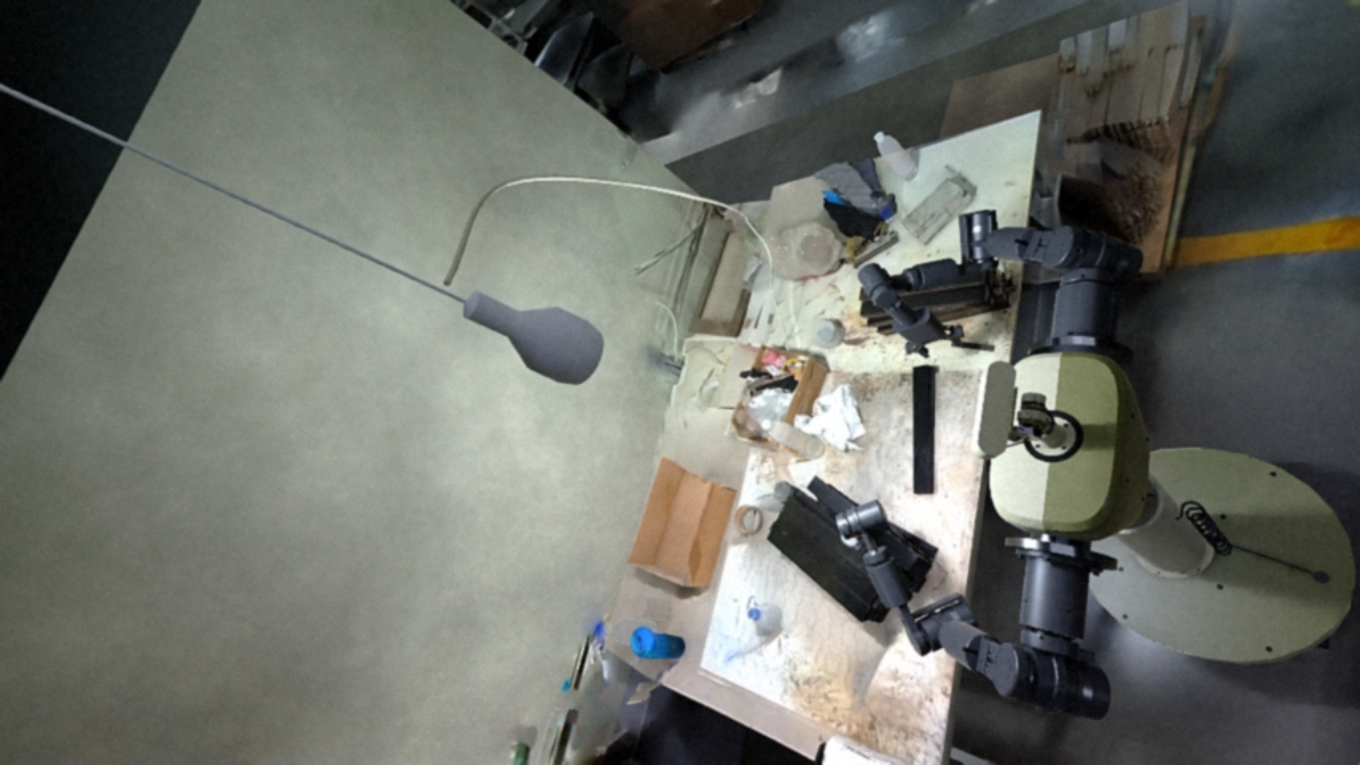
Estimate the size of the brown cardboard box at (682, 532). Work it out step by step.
Actual span ≈ 40.8 cm
Endpoints: (667, 578), (701, 475)
Span in the image = √((701 - 667)² + (578 - 475)²) = 108 px
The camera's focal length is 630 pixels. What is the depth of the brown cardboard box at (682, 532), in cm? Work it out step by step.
Depth = focal length · actual span / span in the image = 630 · 40.8 / 108 = 238.0 cm
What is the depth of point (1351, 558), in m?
1.51
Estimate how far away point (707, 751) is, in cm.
268.3
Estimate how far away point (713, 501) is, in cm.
222.4
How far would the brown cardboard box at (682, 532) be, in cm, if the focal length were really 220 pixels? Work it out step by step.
Depth = focal length · actual span / span in the image = 220 · 40.8 / 108 = 83.1 cm
